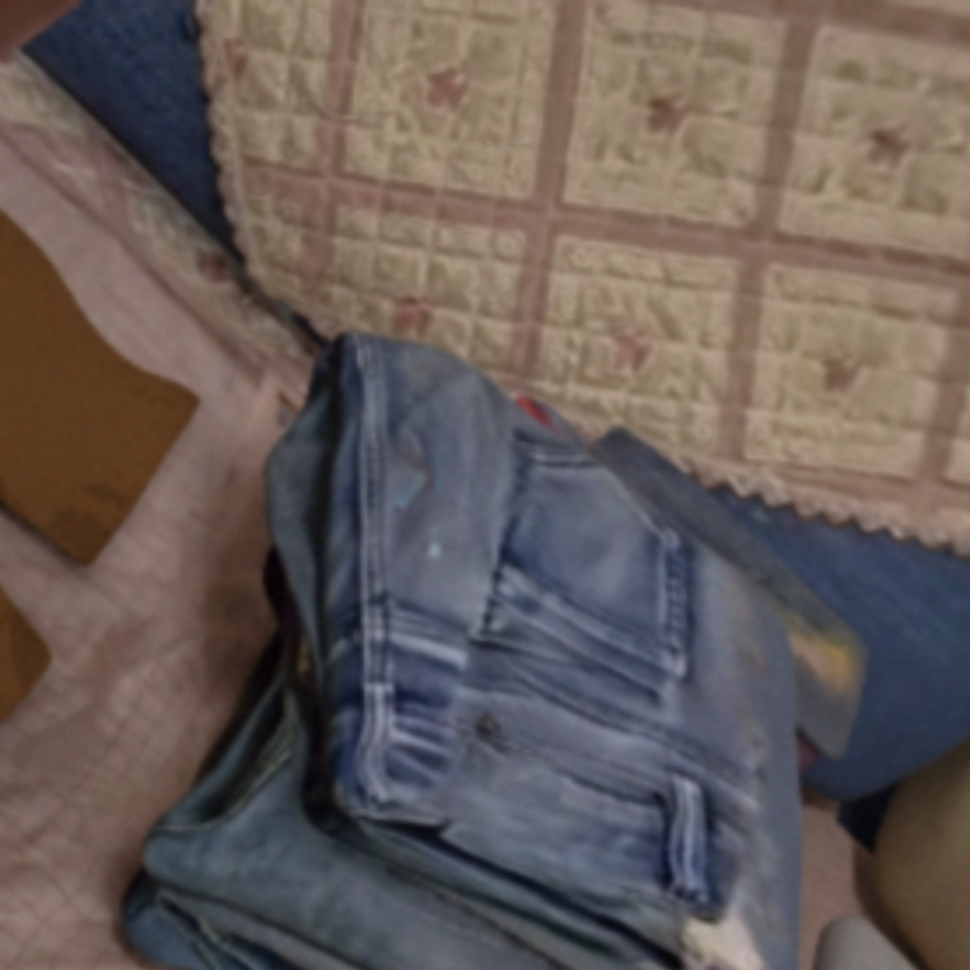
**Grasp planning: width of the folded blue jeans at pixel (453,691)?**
Approximately 28.4 centimetres.

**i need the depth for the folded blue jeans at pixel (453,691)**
Approximately 92.8 centimetres.

